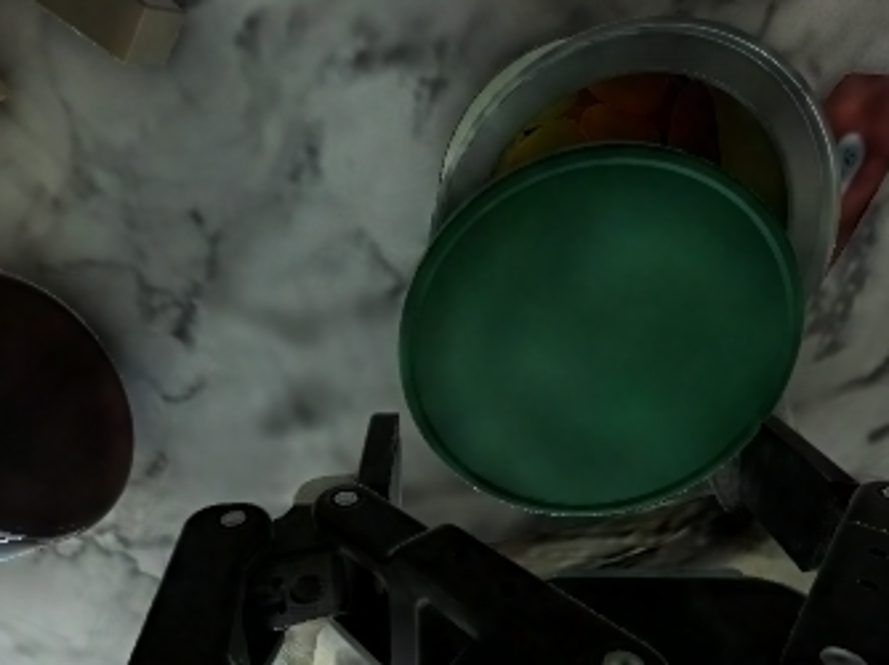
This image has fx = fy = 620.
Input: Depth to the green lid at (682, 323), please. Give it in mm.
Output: 134 mm
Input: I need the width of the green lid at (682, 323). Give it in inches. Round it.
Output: 3 in
